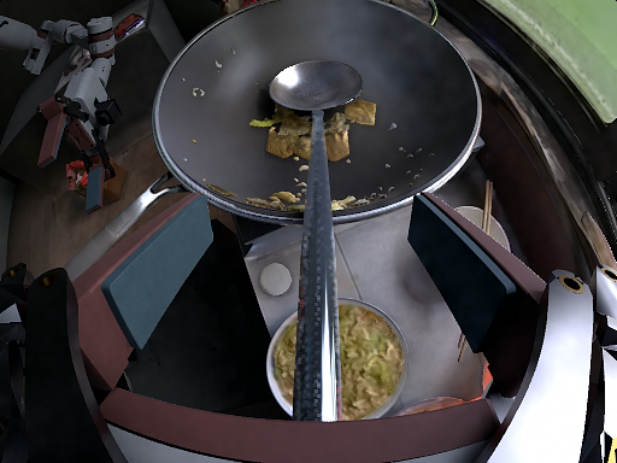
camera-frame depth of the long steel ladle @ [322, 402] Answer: 8.1 cm
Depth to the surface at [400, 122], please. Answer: 30.6 cm
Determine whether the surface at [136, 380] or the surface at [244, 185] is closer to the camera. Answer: the surface at [244, 185]
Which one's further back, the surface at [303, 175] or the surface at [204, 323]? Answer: the surface at [204, 323]
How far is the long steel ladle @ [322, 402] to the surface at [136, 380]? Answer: 92.2 cm
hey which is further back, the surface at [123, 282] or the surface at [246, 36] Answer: the surface at [246, 36]
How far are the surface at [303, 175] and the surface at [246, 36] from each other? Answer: 23.5 cm
